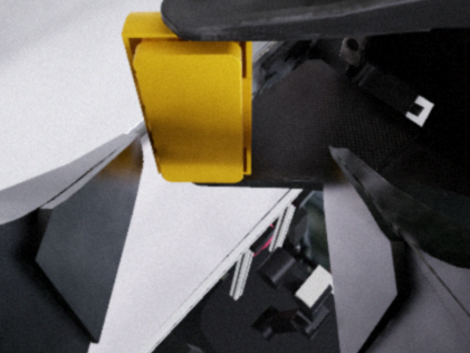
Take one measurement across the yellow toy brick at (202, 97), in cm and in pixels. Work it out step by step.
True size ≈ 3.1 cm
Opposite edges: (138, 97), (251, 97)
Size in the image = 251 − 138 = 113 px
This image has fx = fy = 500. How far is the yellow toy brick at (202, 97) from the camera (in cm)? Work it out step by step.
Depth = focal length × true size / size in the image = 500 × 3.1 / 113 = 13.7 cm
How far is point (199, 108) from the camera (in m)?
0.134
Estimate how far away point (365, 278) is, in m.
0.097
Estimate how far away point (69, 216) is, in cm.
9.4
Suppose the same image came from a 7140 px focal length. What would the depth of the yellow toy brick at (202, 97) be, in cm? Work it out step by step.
Depth = focal length × true size / size in the image = 7140 × 3.1 / 113 = 195.9 cm
